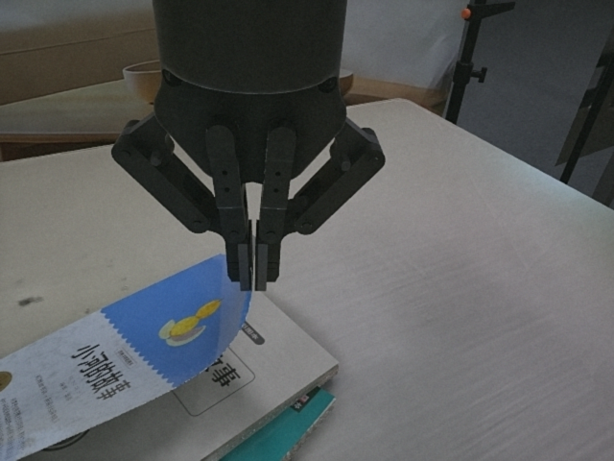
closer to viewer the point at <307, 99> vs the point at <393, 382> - The point at <307, 99>.
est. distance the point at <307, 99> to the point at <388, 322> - 8.8 inches.
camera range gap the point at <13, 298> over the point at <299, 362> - 2.5 inches.
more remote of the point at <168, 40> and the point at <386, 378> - The point at <386, 378>.
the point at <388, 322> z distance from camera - 14.4 inches.
